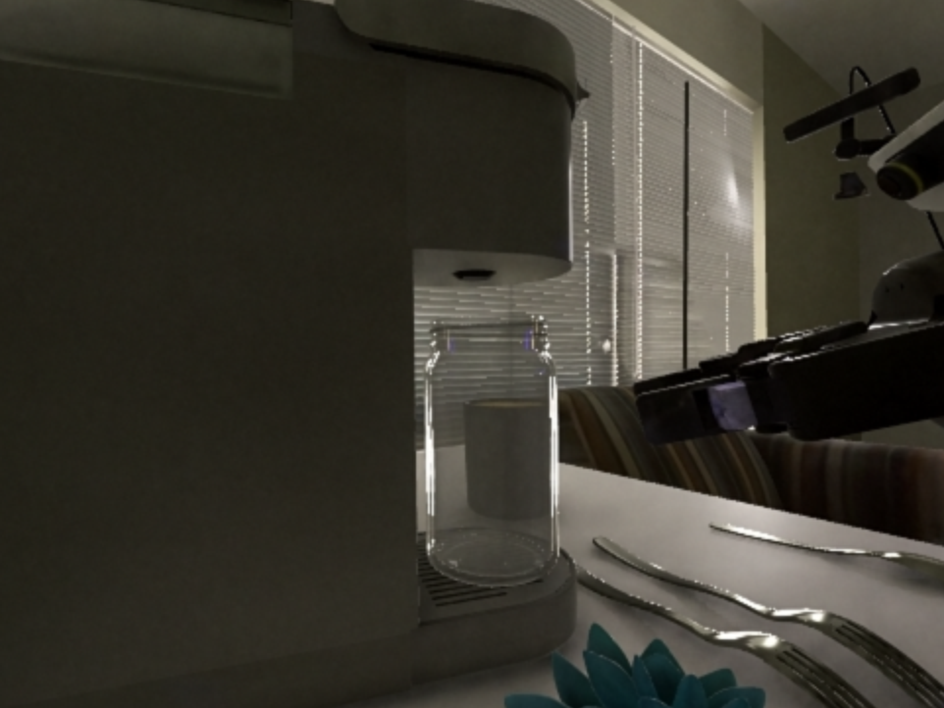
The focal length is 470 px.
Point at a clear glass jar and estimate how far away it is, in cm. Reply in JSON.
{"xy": [495, 538], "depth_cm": 23.3}
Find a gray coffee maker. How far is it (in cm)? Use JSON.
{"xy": [254, 412], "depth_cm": 18.6}
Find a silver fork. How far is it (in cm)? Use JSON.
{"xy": [780, 661], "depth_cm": 19.5}
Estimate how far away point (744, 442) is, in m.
1.052
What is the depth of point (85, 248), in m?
0.170
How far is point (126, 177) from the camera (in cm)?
17.4
